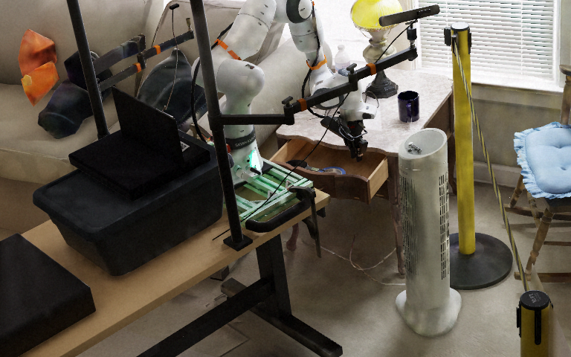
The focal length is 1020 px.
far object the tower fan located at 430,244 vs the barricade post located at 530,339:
tower fan
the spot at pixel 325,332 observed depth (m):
3.74
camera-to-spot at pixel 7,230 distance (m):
4.58
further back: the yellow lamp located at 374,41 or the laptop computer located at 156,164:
yellow lamp
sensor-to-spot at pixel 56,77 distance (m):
4.43
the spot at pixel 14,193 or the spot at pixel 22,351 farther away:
spot at pixel 14,193
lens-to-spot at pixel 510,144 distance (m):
4.33
